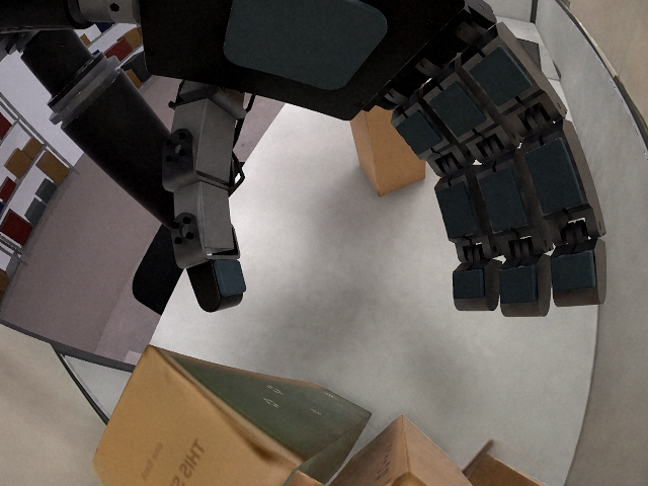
The spot at pixel [227, 177] or the spot at pixel [134, 146]: which one is nearer the camera? Answer in a sentence.
Looking at the spot at pixel [227, 177] and the spot at pixel [134, 146], the camera sits closer to the spot at pixel [227, 177].
The spot at pixel [490, 302] or the spot at pixel [127, 12]: which one is nearer the camera? Answer in a sentence.
Looking at the spot at pixel [490, 302] and the spot at pixel [127, 12], the camera sits closer to the spot at pixel [127, 12].
does the spot at pixel [586, 181] exceed 20 cm in distance from the camera
No.
Straight-line distance, the spot at pixel [134, 146] to the spot at pixel [127, 12]? No need to be exact. Answer in a sentence.
The vector from the spot at pixel [134, 146] to the spot at pixel [127, 12] has a length of 45 cm.
Camera distance of the spot at pixel [145, 31]? No need to be exact. Answer in a sentence.
In this image, the depth of the spot at pixel [145, 31] is roughly 10 cm.
